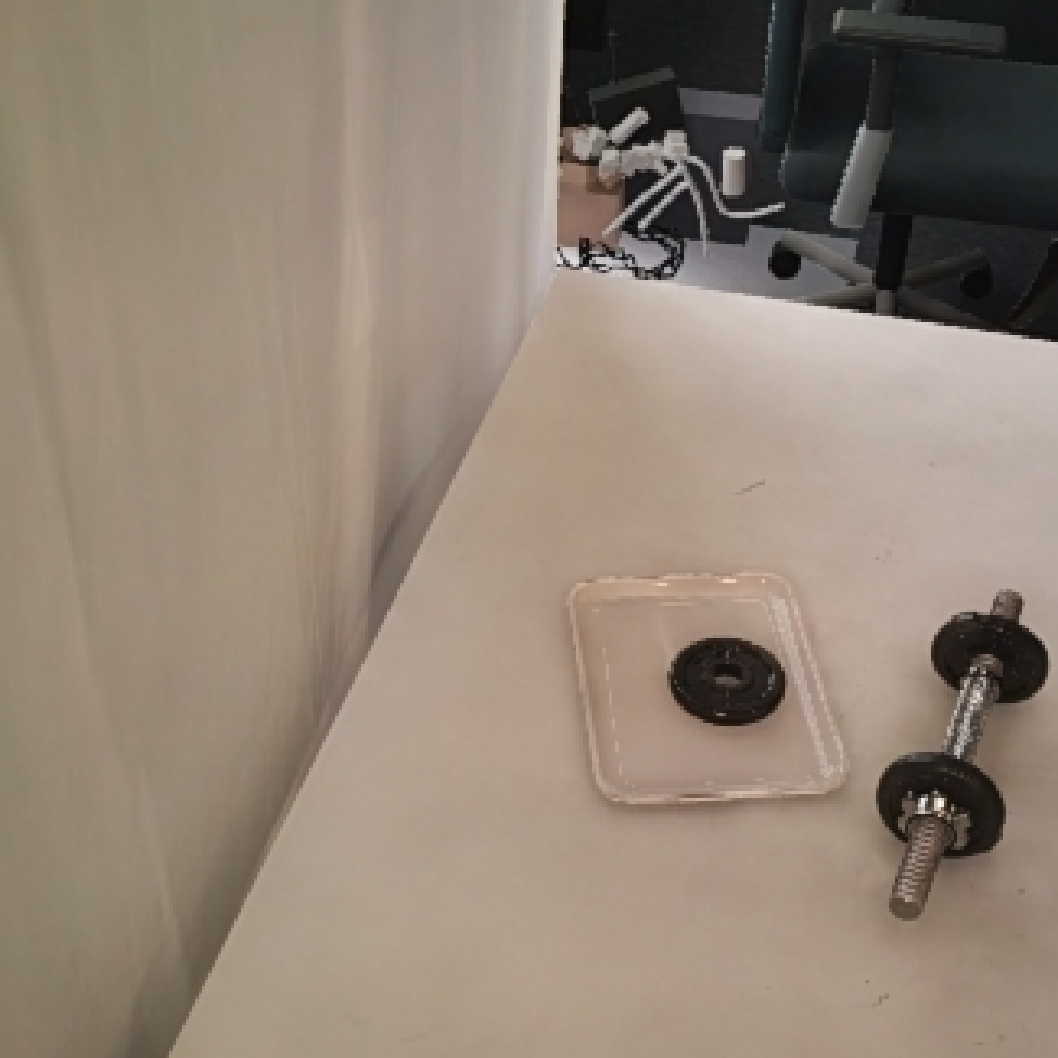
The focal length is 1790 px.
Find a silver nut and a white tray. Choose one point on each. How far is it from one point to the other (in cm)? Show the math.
Silver nut: pixel (955, 831), depth ≈ 126.6 cm
White tray: pixel (629, 665), depth ≈ 146.0 cm
Gap in the image plane ≈ 25.4 cm
Depth gap = 146.0 - 126.6 = 19.4 cm
Total distance = √(gap in the image plane² + depth gap²) = √(25.4² + 19.4²) = 32.0 cm
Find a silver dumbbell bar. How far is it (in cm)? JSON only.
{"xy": [971, 724], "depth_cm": 134.6}
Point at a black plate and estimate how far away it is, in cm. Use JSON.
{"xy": [961, 779], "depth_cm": 126.0}
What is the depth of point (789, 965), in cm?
123.6
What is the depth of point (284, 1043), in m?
1.166
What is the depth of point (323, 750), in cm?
137.4
